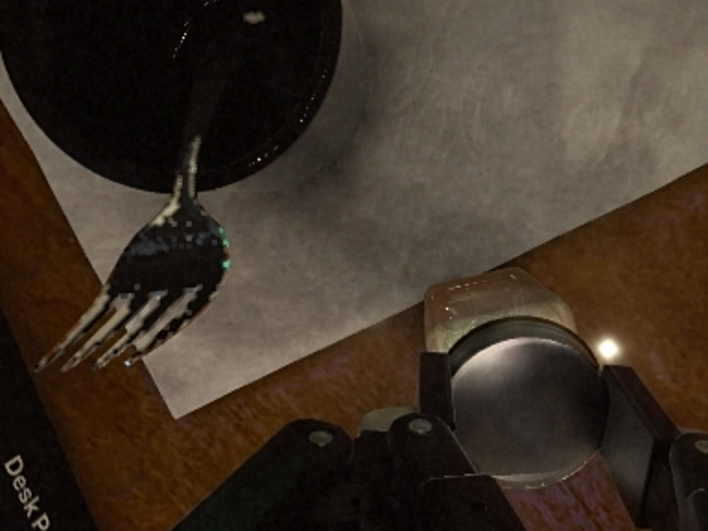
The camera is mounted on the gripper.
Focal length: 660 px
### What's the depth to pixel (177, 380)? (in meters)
0.259 m.

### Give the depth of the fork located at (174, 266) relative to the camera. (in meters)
0.147 m.

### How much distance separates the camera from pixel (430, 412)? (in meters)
0.134 m.

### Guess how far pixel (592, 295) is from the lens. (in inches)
10.1 in.

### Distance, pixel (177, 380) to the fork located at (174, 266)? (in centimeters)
12.3 cm.

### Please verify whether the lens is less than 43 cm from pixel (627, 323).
Yes.

